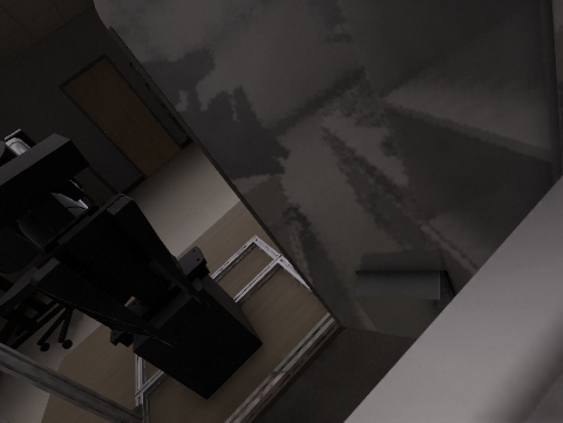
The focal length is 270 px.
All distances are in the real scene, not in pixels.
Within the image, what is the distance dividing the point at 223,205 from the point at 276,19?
6.458 feet

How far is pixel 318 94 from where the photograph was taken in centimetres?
18.6

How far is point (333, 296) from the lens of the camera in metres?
0.37

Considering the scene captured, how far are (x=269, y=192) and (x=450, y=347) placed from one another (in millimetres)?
185

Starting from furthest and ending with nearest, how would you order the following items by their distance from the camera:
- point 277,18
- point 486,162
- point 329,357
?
1. point 329,357
2. point 486,162
3. point 277,18

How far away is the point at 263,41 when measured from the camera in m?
0.17

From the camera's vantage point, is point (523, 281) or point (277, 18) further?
point (277, 18)

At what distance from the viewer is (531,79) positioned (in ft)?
0.49

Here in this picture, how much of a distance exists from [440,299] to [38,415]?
2.03 m

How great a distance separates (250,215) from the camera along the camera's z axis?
92.9cm

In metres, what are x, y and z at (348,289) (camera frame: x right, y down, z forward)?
(0.081, 0.096, 0.344)

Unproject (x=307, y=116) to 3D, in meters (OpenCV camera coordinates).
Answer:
(0.018, -0.069, 0.200)

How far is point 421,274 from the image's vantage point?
10.81 inches

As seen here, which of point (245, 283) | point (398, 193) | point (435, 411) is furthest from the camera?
point (245, 283)

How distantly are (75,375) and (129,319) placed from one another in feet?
2.80

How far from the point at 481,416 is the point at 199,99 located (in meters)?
0.25

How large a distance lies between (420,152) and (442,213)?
0.191 feet

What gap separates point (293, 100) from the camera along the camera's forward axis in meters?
0.19

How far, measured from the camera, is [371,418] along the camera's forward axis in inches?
4.75

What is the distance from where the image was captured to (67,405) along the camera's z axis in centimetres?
67.2

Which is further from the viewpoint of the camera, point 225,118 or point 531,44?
point 225,118

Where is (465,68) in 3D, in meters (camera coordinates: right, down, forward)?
(0.095, -0.075, 0.153)
